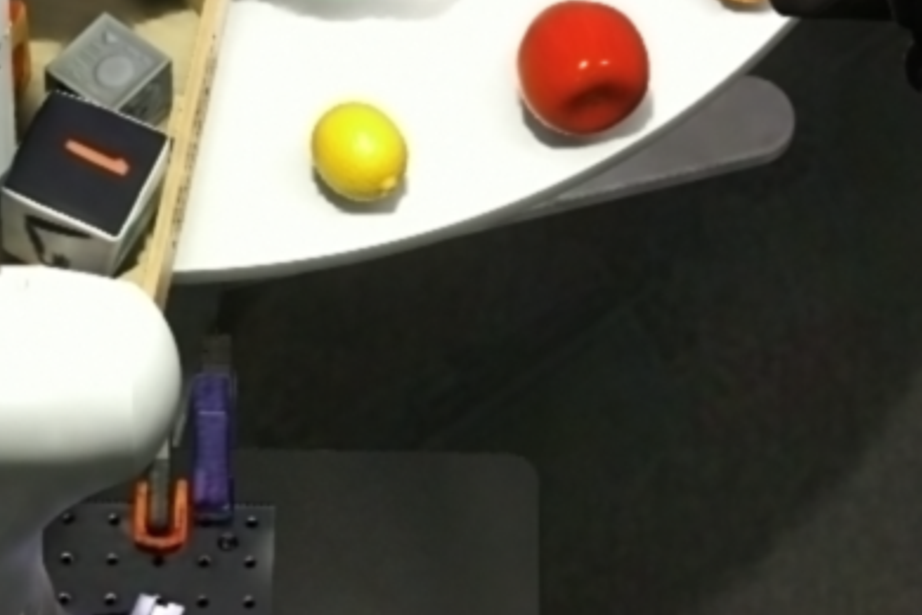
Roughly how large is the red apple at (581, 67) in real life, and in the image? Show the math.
Physical span ≈ 8.0 cm
Edge pixels: (515, 67), (650, 67)
Span in pixels = 650 − 515 = 135 px
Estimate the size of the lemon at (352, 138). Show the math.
Physical span ≈ 5.9 cm
Edge pixels: (336, 106), (381, 195)
Span in pixels = √((381 − 336)² + (195 − 106)²) = 100 px
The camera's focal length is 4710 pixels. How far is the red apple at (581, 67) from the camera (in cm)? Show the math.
Depth = focal length × physical span / span in pixels = 4710 × 8.0 / 135 = 279.1 cm
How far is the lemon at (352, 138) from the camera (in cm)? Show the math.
Depth = focal length × physical span / span in pixels = 4710 × 5.9 / 100 = 277.9 cm
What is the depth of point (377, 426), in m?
3.578
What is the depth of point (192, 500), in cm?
261.1
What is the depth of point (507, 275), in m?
3.657
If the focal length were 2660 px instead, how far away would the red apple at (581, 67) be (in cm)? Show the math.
Depth = focal length × physical span / span in pixels = 2660 × 8.0 / 135 = 157.6 cm
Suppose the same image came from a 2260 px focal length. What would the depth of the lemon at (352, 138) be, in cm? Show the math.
Depth = focal length × physical span / span in pixels = 2260 × 5.9 / 100 = 133.3 cm
